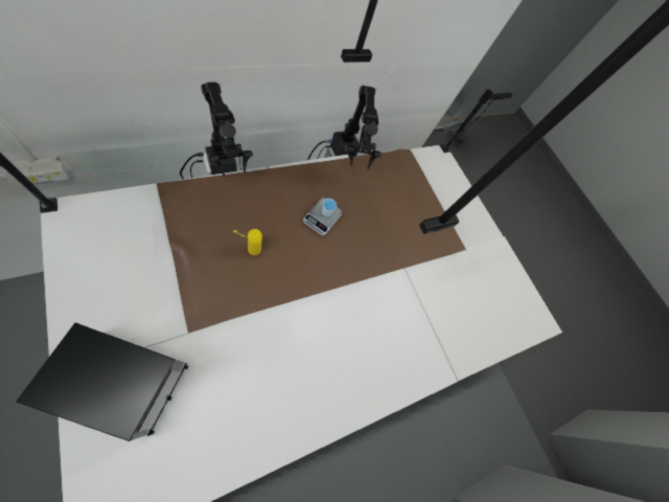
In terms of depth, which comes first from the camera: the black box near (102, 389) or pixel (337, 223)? black box near (102, 389)
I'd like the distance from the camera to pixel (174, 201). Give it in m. 1.59
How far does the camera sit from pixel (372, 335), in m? 1.55
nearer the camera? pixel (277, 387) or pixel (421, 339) pixel (277, 387)
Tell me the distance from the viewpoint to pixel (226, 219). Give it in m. 1.62
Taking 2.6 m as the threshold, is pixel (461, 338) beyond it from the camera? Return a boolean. False
